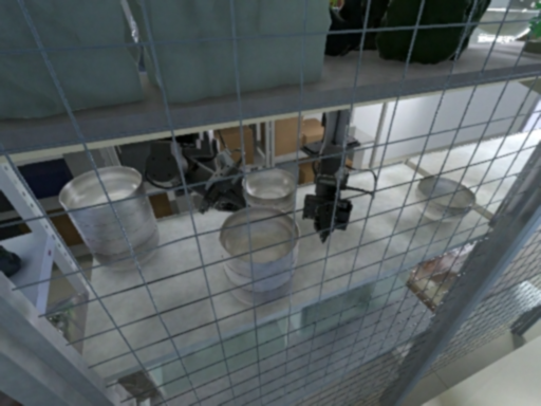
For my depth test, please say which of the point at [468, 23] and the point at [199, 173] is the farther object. The point at [199, 173].
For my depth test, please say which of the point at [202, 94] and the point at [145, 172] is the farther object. The point at [145, 172].
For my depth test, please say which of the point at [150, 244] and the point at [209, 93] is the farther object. The point at [150, 244].
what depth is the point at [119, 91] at About 9.6 inches.
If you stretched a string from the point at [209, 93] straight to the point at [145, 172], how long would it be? About 11.3 inches.
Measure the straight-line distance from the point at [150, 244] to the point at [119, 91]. About 14.9 inches.
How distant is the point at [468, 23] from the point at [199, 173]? About 18.0 inches.
